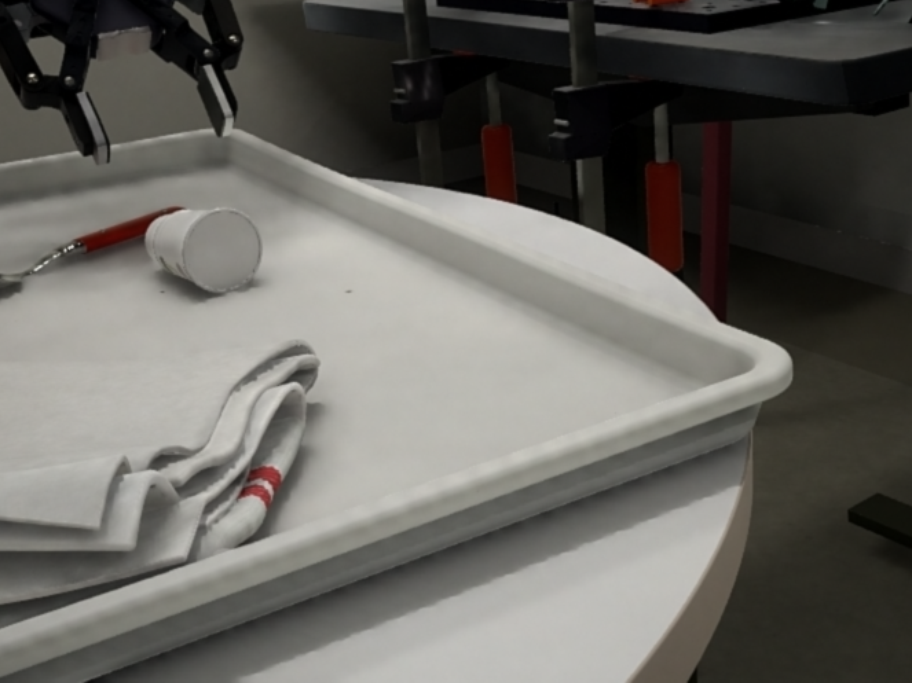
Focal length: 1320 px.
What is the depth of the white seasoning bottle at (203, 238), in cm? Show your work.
Actual size ≈ 4.2 cm
Endpoints: (203, 210), (203, 288)
Size in the image = 288 − 210 = 78 px
Depth = focal length × actual size / size in the image = 1320 × 4.2 / 78 = 71.1 cm
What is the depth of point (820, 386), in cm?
238.7
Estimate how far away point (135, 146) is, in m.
0.97
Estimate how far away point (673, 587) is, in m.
0.42
